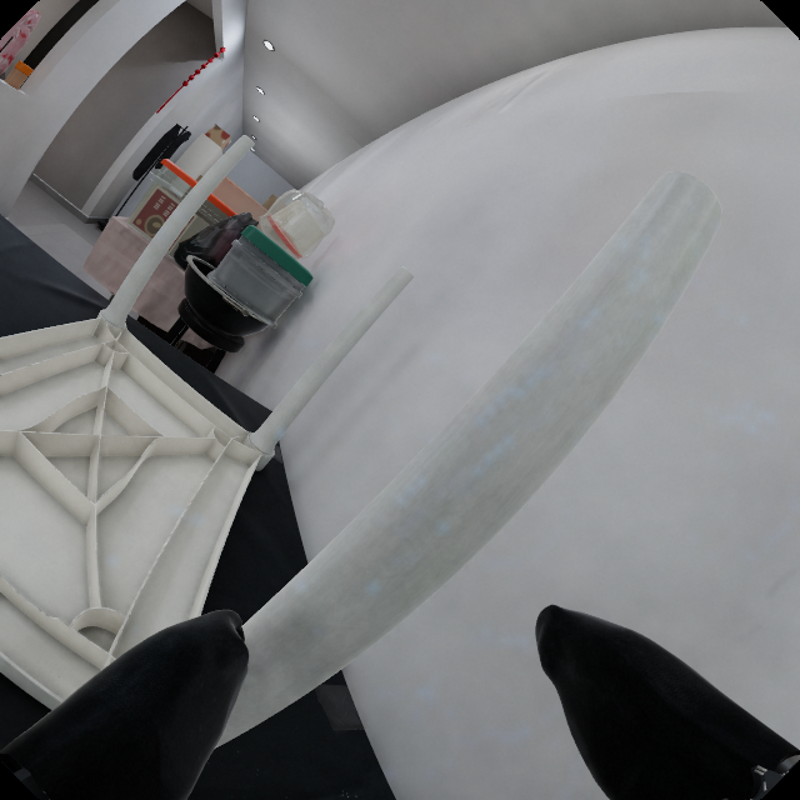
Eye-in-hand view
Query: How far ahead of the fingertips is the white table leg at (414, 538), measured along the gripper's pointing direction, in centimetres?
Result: 0.8cm
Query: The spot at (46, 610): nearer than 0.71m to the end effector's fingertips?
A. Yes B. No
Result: A. Yes
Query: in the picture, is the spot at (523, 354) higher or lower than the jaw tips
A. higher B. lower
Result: A. higher
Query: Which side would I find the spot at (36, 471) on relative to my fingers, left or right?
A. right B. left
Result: B. left
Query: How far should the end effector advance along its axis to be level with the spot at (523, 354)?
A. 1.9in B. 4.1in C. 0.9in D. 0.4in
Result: D. 0.4in
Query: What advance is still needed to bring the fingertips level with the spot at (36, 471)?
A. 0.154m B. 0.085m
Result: A. 0.154m
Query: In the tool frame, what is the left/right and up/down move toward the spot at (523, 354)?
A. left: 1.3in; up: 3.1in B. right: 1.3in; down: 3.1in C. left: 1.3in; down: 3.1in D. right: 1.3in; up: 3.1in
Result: D. right: 1.3in; up: 3.1in
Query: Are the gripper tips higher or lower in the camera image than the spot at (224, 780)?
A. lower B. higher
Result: B. higher
